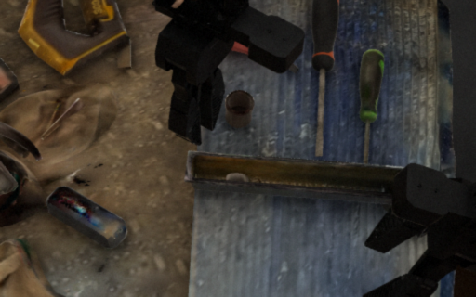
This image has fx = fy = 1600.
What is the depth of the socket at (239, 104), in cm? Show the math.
Real size ~ 4.7 cm
Edges: (239, 90), (239, 127)
Size in the image = 127 - 90 = 37 px
Depth = focal length * real size / size in the image = 1600 * 4.7 / 37 = 203.2 cm
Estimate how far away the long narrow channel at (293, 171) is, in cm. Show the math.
Real size ~ 4.5 cm
Edges: (292, 196), (295, 158)
Size in the image = sqrt((295 - 292)**2 + (196 - 158)**2) = 38 px
Depth = focal length * real size / size in the image = 1600 * 4.5 / 38 = 189.5 cm
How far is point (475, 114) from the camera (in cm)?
246.8
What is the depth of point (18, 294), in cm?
187.1
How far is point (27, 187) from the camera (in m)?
1.977
